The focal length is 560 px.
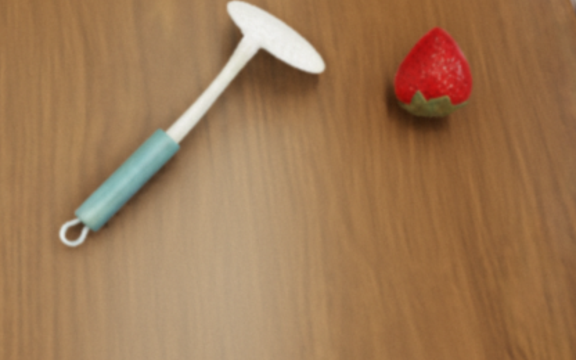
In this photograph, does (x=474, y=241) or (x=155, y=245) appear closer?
(x=155, y=245)

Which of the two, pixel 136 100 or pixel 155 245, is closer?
pixel 155 245

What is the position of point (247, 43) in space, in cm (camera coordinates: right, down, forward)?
(-2.0, -6.4, 26.9)

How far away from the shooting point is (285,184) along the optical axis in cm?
29.1

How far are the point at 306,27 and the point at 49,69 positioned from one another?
0.143m

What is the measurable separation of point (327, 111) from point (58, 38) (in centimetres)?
14.6

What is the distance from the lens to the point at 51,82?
283 mm

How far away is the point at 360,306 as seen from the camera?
0.904ft

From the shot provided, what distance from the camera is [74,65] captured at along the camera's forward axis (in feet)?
0.948

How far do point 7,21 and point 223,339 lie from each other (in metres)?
0.196

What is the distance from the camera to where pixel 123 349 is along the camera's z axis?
0.244 meters

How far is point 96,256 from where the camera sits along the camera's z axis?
25.6cm

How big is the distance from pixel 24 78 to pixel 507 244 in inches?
10.51

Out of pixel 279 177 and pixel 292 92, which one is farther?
pixel 292 92

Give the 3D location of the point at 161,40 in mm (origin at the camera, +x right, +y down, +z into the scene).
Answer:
(-69, -74, 306)

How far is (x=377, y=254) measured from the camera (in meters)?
0.288

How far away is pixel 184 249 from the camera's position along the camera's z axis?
266mm
